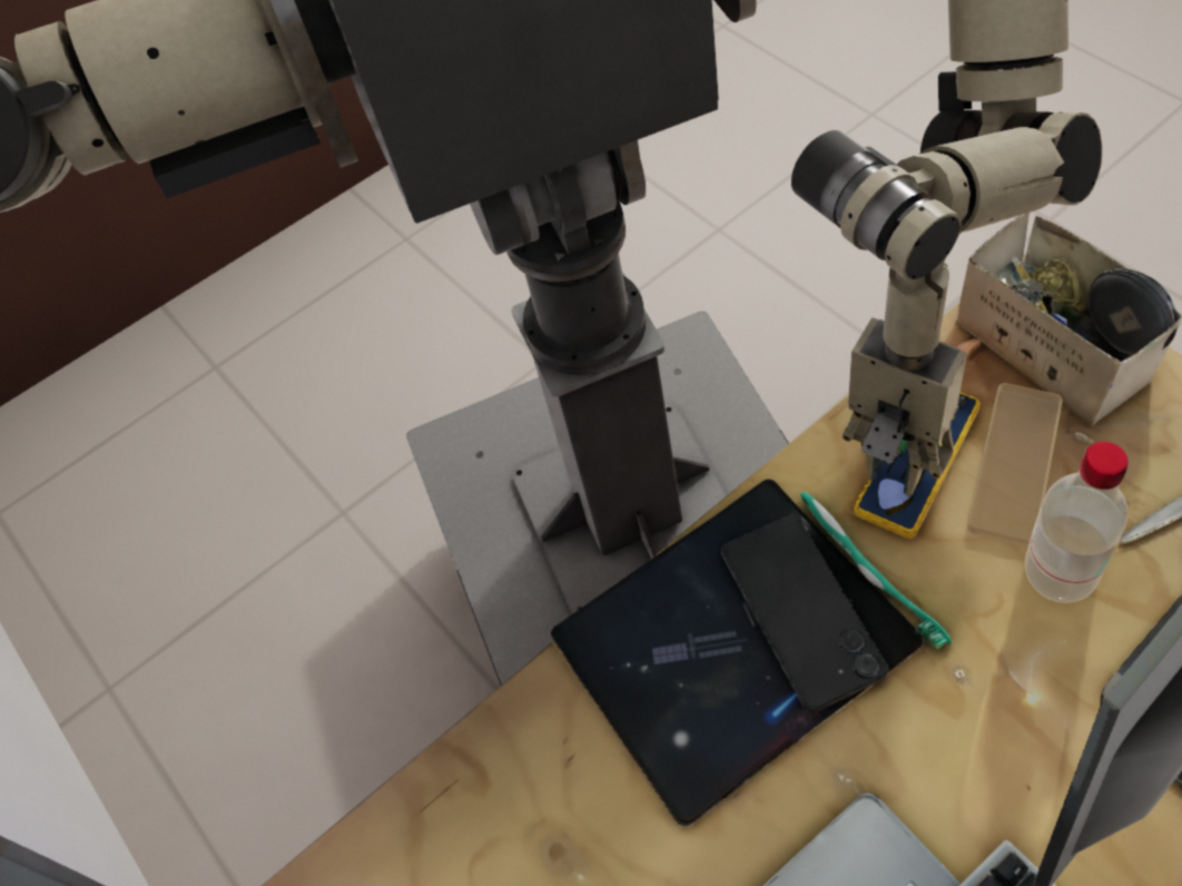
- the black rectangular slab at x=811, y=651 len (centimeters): 17.0
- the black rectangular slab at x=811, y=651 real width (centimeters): 7.7
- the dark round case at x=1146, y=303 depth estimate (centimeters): 110.2
